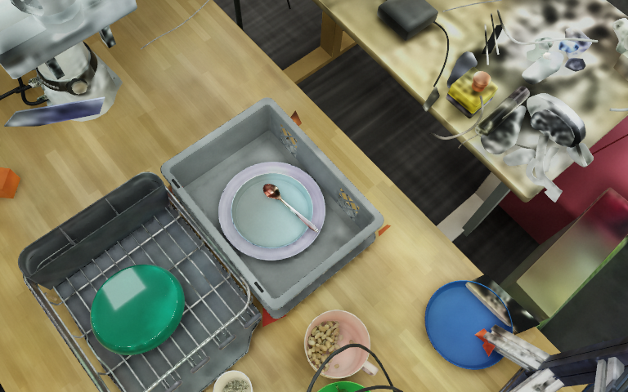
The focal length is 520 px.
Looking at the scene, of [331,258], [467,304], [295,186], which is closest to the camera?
[331,258]

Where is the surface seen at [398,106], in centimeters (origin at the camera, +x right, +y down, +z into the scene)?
(35.7, -37.8, 217.8)

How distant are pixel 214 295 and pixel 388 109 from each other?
4.385ft

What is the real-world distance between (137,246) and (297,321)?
1.240 feet

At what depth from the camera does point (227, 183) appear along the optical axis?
120.6 cm

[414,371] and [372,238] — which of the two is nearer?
[414,371]

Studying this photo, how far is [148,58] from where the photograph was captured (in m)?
1.35

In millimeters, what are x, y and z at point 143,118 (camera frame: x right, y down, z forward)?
(-420, -190, 1272)

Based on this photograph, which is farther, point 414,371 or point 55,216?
point 55,216

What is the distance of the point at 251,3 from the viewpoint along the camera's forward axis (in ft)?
7.80

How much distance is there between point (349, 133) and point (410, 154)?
0.853 ft

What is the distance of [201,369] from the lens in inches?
40.21

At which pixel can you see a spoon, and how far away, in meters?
[273, 193], 1.192 meters

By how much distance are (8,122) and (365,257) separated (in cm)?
74.8

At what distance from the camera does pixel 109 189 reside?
1.19m

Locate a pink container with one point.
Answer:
(347,327)

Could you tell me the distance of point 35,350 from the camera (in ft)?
3.42

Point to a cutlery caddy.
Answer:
[125, 200]

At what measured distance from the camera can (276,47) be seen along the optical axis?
2.28 metres

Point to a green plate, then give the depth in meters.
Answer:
(132,300), 1.004 meters

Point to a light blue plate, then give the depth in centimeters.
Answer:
(262, 224), 116.3 centimeters

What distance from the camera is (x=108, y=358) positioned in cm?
101.8
